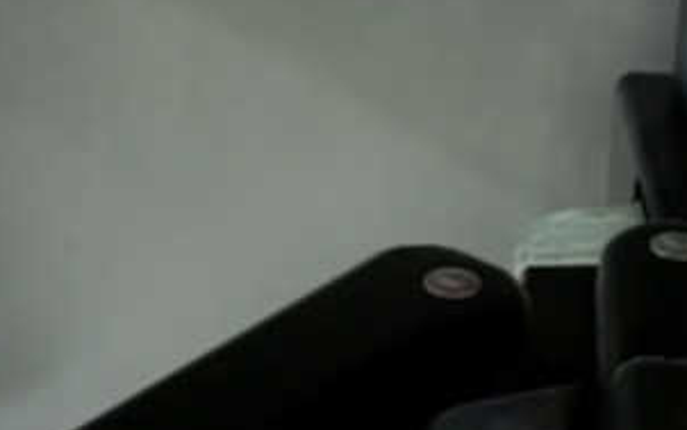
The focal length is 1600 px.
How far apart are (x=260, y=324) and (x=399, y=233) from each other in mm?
69

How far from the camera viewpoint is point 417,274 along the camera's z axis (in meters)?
0.12

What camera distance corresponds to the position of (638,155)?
5.82 inches

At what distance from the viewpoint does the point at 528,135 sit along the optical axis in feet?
0.58

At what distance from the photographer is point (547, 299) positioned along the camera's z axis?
0.13m

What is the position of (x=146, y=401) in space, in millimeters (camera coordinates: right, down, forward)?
(-13, 12, 106)

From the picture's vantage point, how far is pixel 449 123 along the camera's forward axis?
0.18m

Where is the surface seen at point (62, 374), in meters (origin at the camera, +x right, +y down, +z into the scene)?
(-0.033, 0.019, 0.188)

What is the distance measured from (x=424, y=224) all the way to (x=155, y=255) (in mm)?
31

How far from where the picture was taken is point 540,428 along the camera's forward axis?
121 mm

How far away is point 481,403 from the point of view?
118 mm

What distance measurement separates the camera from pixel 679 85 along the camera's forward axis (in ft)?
0.51

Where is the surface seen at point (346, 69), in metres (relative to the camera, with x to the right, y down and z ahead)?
(0.000, -0.016, 0.173)

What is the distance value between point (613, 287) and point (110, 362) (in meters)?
0.08

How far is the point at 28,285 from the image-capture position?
182 mm
